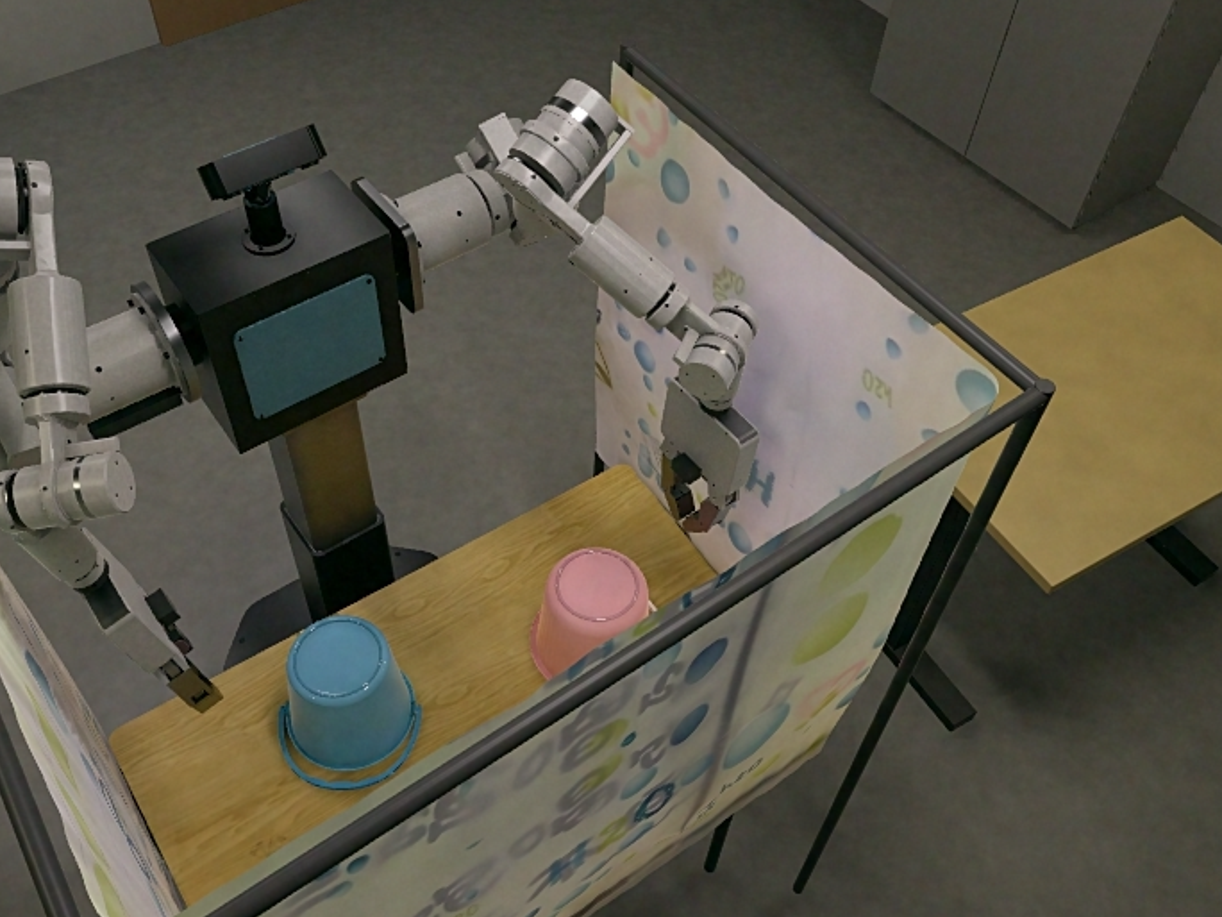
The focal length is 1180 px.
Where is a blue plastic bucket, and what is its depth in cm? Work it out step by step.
Location: (370, 703)
Edges: (350, 617), (350, 789)
Size in the image = 789 - 617 = 172 px
True size ≈ 26.3 cm
Distance = focal length × true size / size in the image = 1180 × 26.3 / 172 = 180.4 cm
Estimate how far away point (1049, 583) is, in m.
2.081
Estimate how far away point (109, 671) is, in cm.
273.7
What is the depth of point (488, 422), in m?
3.245
